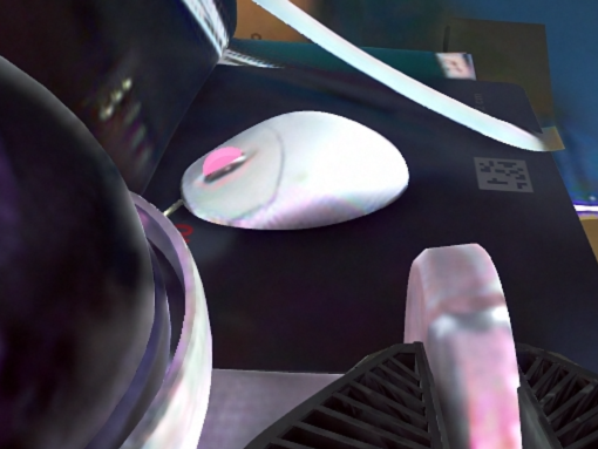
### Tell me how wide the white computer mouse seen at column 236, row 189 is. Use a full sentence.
The physical width of the white computer mouse seen at column 236, row 189 comes out to 55 mm.

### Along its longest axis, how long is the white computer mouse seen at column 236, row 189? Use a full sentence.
In the real world, the longest dimension of the white computer mouse seen at column 236, row 189 is about 105 mm.

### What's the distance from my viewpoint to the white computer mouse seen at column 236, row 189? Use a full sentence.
Judging by eye, the white computer mouse seen at column 236, row 189 is 284 mm from the camera.

